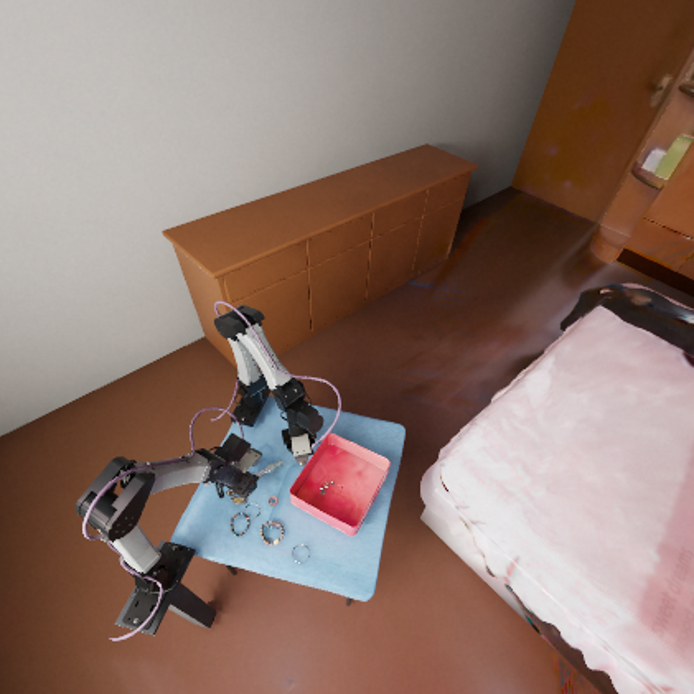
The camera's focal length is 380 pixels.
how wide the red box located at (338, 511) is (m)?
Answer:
0.246 metres
